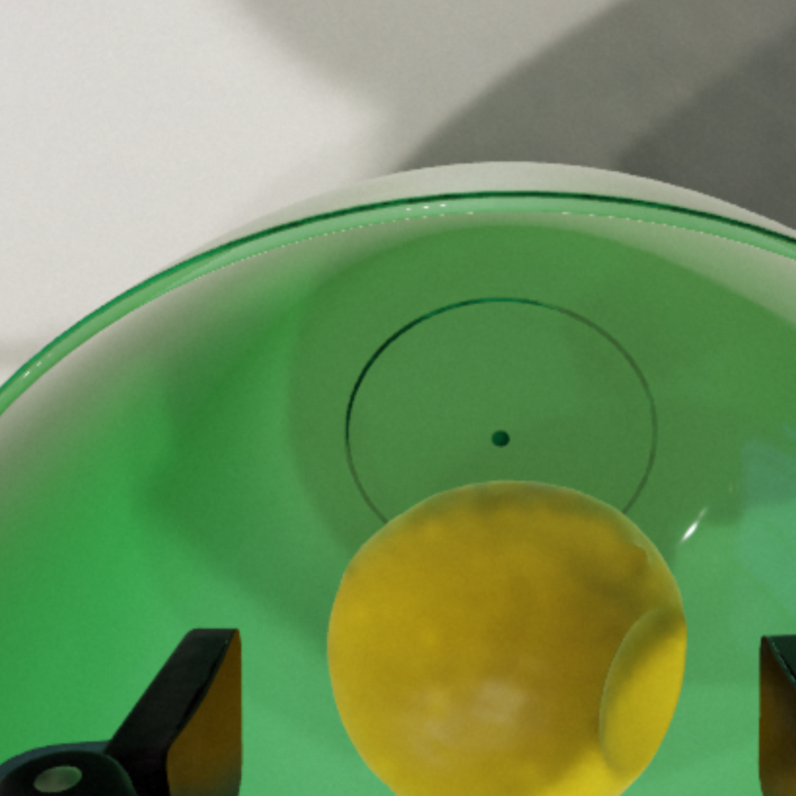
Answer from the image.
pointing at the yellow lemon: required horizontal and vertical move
2 mm to the left and 1 mm up
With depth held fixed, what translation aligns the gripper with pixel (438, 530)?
9 mm to the left and 10 mm up
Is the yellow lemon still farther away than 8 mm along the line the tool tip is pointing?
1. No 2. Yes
2. Yes
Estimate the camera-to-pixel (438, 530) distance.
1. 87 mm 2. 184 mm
2. 184 mm
